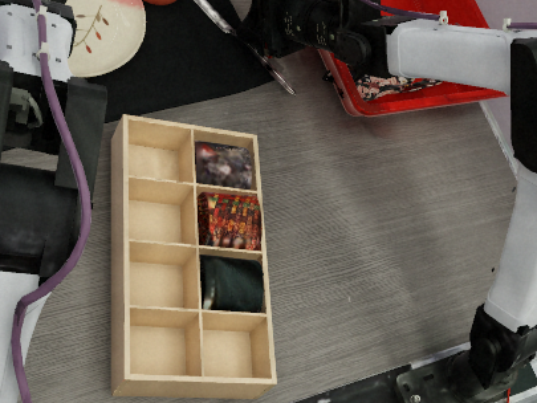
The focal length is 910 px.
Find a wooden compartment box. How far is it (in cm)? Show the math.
Pixel: (153, 180)
Endpoints: (111, 256), (266, 256)
Apparent span = 266 − 111 = 155 px
Real span ≈ 16.8 cm
Distance from the camera = focal length × real span / apparent span = 910 × 16.8 / 155 = 98.6 cm
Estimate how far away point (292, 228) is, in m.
1.115
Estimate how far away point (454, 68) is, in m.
0.925
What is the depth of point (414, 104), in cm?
119.4
